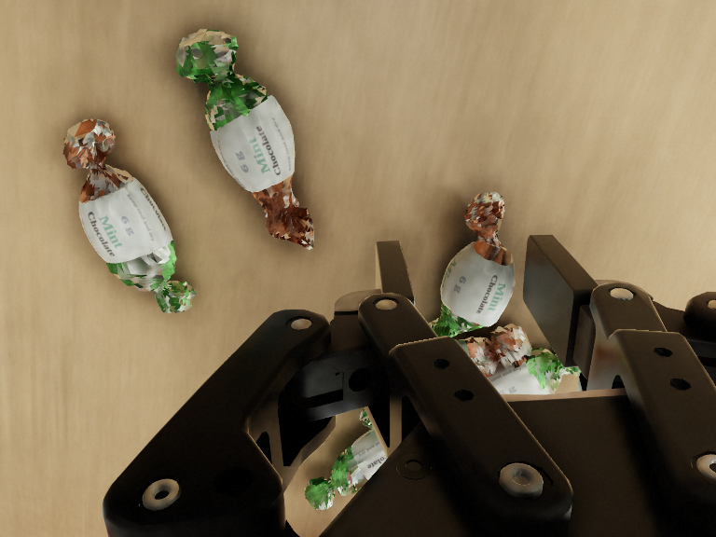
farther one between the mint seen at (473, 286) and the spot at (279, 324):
The mint seen at (473, 286)
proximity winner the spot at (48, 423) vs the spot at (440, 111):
The spot at (440, 111)
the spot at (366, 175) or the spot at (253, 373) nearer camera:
The spot at (253, 373)
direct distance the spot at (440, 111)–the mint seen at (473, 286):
5 centimetres
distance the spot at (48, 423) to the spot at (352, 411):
11 centimetres
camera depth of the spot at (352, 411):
21 centimetres
